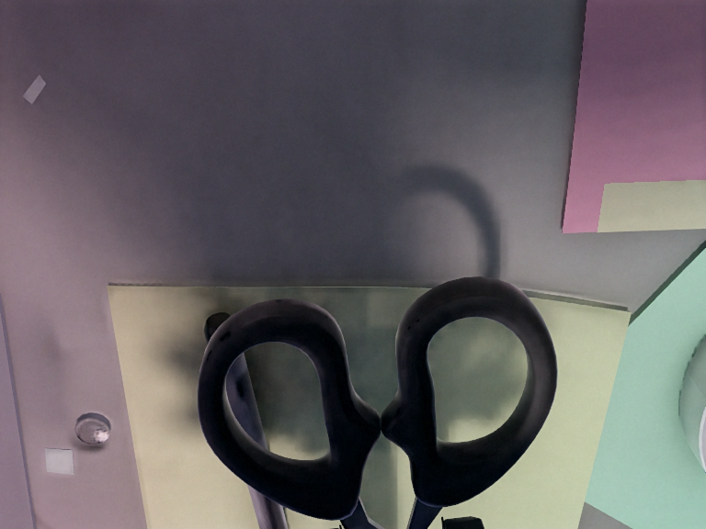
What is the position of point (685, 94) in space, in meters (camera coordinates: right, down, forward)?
(0.068, -0.035, 0.153)

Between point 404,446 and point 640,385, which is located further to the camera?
point 640,385

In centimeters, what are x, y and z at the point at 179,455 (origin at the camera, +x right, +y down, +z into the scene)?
(-4.6, 5.1, 20.0)

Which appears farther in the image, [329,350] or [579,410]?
[579,410]

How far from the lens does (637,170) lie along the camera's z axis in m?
0.162

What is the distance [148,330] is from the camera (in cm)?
17.9

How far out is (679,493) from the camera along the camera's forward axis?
0.711ft

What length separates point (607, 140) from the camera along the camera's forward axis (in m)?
0.158

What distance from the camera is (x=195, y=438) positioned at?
197mm

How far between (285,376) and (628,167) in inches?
3.69

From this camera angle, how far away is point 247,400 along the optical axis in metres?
0.183

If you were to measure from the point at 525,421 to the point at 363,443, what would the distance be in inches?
1.25

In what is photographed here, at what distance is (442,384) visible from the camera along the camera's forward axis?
7.48 inches

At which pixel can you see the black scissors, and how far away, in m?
(314,494), 0.154 m

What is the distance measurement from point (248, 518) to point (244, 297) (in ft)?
0.250

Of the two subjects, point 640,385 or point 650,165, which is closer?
point 650,165

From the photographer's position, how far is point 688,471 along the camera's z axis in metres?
0.212
